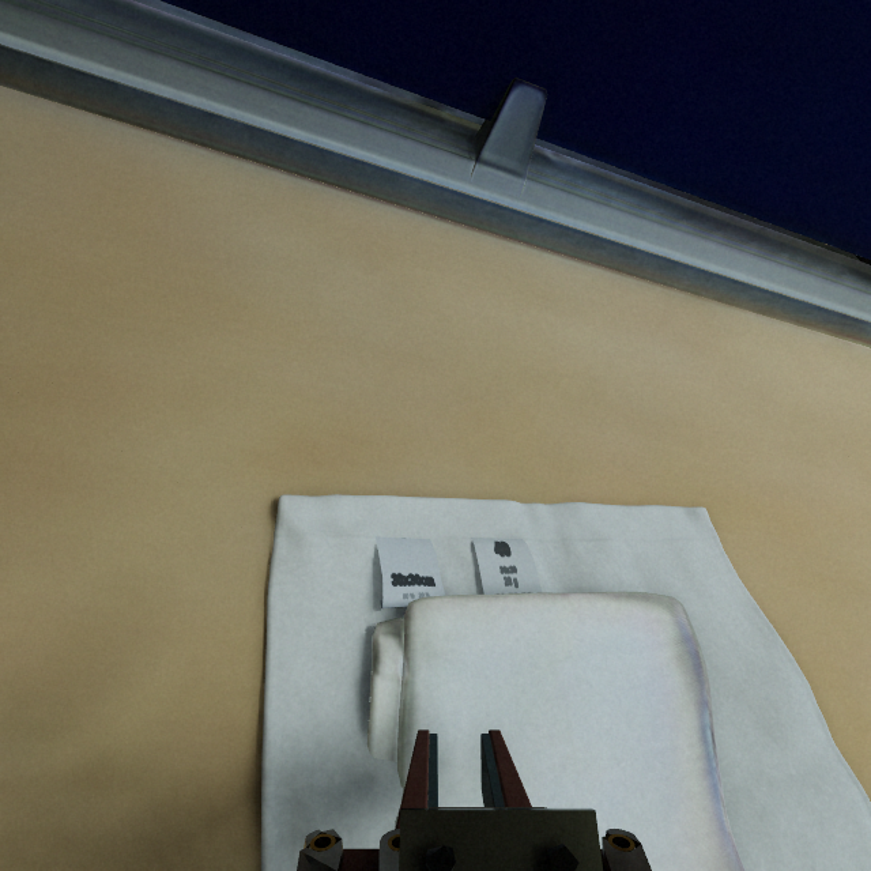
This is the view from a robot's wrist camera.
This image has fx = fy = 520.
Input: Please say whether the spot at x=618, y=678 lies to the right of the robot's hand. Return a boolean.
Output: true
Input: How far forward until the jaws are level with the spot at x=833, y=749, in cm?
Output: around 10.2 cm
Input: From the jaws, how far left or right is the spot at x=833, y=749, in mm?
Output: 209 mm right
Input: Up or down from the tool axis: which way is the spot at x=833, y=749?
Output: down
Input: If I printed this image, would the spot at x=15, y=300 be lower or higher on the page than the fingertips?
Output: higher
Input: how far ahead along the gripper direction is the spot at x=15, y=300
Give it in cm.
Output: around 9.2 cm
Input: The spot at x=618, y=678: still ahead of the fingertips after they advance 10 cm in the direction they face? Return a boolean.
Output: false
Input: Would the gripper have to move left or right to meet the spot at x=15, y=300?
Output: left
